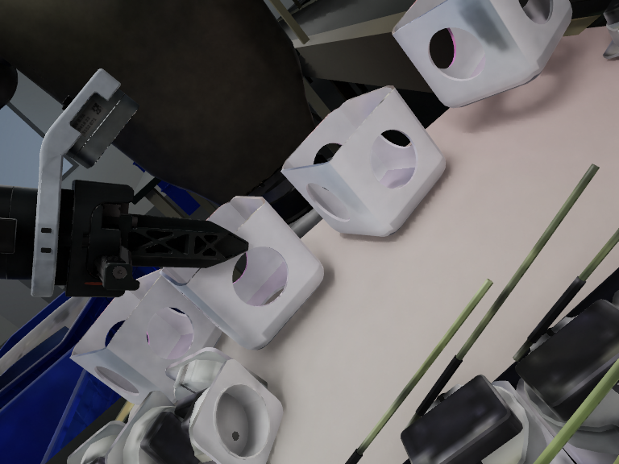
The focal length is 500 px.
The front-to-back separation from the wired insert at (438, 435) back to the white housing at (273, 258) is 9.6 in.
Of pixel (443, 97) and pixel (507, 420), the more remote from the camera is pixel (443, 97).
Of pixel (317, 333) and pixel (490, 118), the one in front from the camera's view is pixel (317, 333).
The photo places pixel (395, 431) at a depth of 8.9 in.
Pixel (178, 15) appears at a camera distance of 15.8 in.
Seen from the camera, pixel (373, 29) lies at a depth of 39.3 in.
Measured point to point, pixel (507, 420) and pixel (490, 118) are 11.0 in apart.
